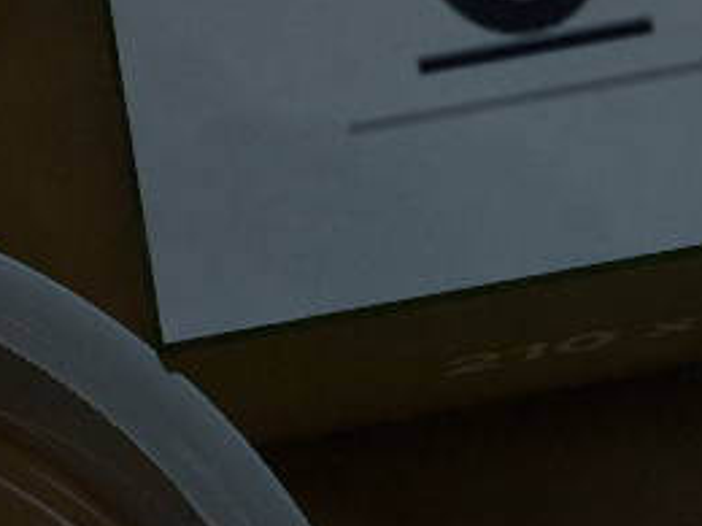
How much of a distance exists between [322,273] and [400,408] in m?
0.041

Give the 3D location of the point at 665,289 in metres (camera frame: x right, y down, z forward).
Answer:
(0.022, 0.002, 0.136)

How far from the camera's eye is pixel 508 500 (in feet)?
0.556

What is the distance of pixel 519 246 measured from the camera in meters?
0.126

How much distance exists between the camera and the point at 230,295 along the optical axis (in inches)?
4.95

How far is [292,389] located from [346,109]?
27mm

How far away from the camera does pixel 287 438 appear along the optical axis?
0.169 metres

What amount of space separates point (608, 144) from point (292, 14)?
2.2cm

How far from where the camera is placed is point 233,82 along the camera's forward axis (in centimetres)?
12.9

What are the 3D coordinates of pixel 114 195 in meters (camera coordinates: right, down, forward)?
(-0.021, -0.006, 0.177)

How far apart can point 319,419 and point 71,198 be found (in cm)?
3.2

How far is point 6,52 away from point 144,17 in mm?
53

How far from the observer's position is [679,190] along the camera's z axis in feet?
0.416

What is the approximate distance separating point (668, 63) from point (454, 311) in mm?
21

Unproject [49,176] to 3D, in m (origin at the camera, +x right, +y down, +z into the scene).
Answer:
(-0.027, -0.008, 0.177)

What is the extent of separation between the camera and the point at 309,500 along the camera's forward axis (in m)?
0.170

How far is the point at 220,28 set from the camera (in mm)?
130

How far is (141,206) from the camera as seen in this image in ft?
0.417

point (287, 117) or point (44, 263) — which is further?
point (44, 263)
